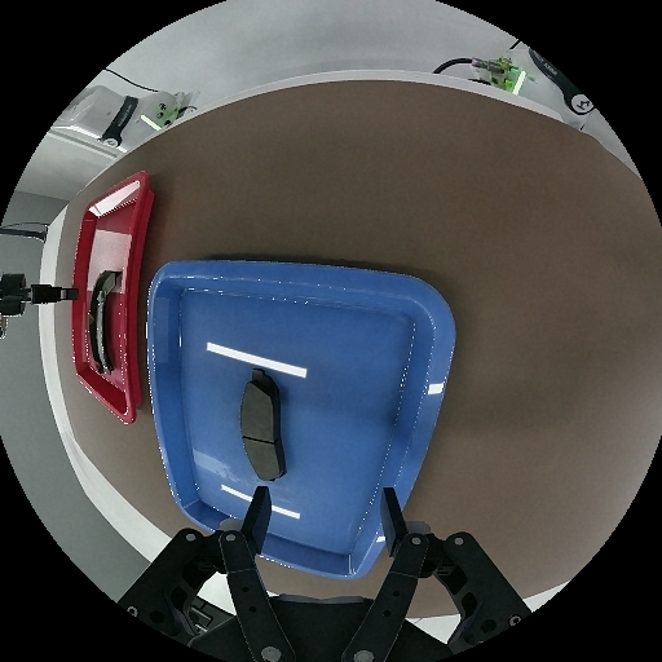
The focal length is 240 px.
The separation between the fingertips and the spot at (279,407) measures 88 millimetres.
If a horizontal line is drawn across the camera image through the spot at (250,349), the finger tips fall below it.
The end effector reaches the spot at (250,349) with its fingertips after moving 65 millimetres to the left, 74 millimetres up and 81 millimetres forward.
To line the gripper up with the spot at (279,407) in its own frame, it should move 40 millimetres to the left and 26 millimetres up.
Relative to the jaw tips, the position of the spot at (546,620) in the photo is lower.
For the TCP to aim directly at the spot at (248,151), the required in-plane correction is 79 millimetres to the left and 270 millimetres up.
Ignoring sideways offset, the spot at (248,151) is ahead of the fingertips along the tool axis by 86 millimetres.
